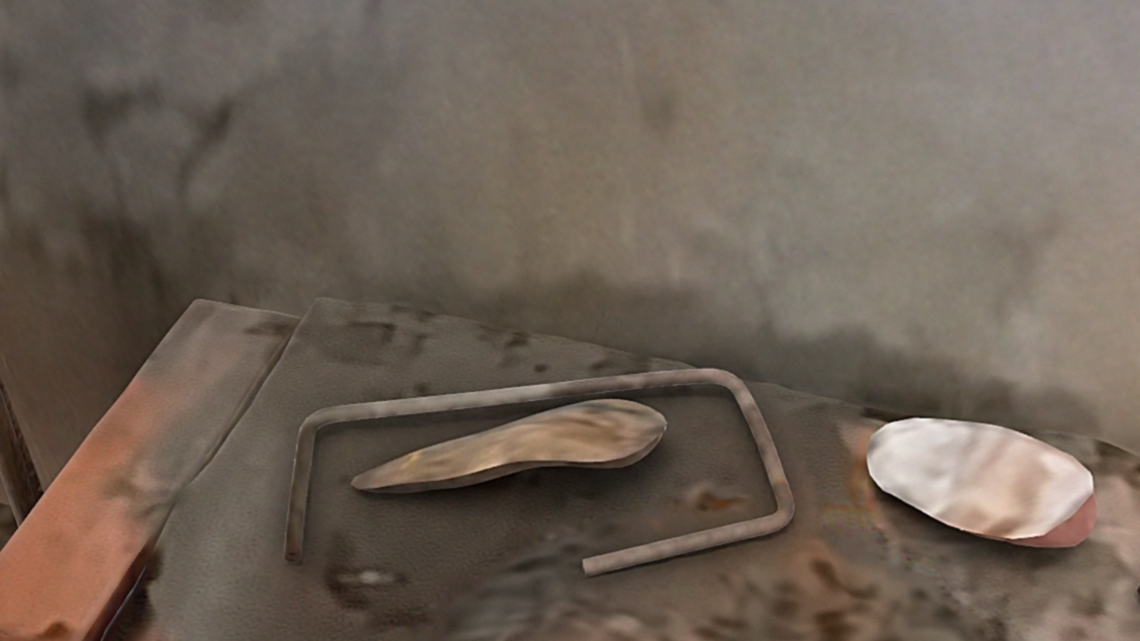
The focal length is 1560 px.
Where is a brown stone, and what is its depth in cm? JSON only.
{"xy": [551, 441], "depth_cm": 47.0}
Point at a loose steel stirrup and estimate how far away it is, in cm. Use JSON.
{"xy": [291, 548], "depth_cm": 46.4}
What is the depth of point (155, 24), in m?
0.498
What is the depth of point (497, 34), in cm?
46.8
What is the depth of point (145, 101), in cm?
52.0
